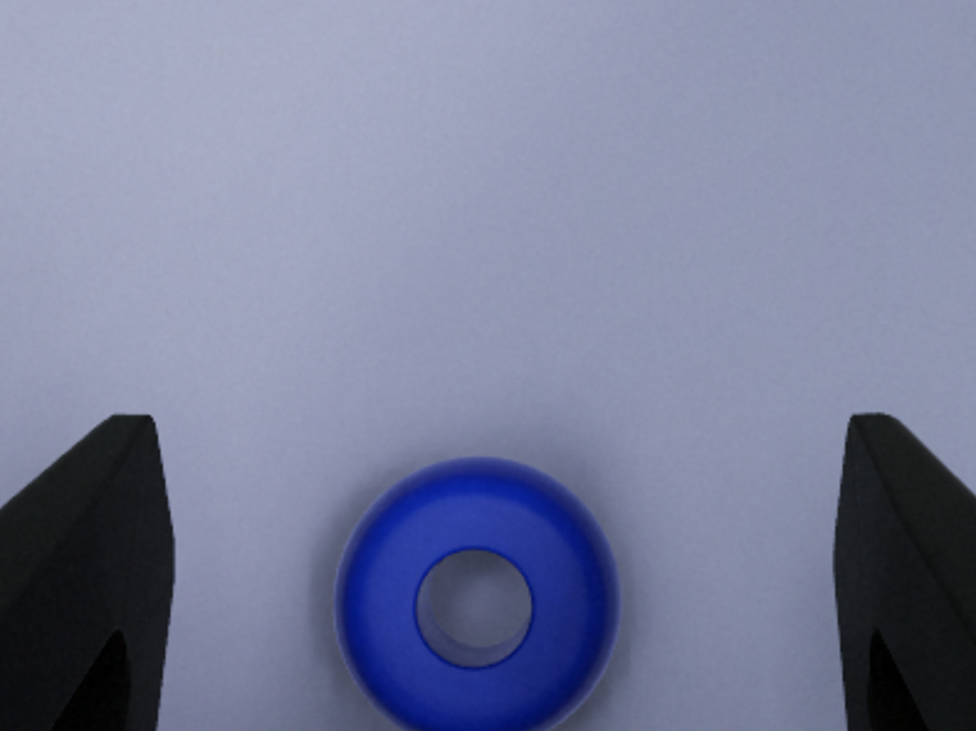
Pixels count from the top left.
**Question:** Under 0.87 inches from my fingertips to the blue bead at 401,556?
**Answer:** no

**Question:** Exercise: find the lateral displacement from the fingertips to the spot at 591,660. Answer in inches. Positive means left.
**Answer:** -0.3

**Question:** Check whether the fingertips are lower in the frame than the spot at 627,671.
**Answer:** no

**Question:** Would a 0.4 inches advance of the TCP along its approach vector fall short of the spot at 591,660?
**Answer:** yes

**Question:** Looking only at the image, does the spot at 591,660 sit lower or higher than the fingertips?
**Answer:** lower

